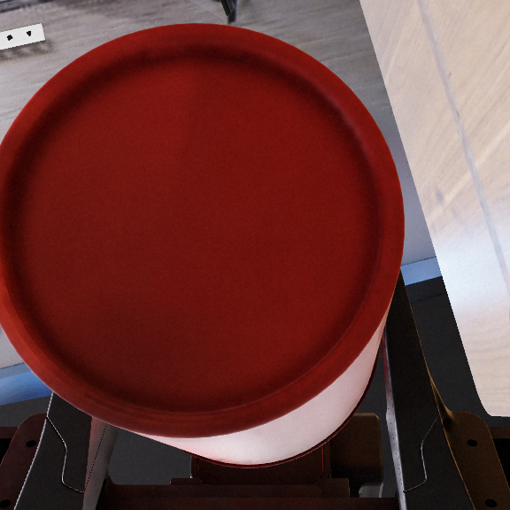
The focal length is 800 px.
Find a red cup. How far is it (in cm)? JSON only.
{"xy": [211, 179], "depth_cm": 9.9}
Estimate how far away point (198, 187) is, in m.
0.099
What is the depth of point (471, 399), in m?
2.002
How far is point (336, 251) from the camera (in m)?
0.097
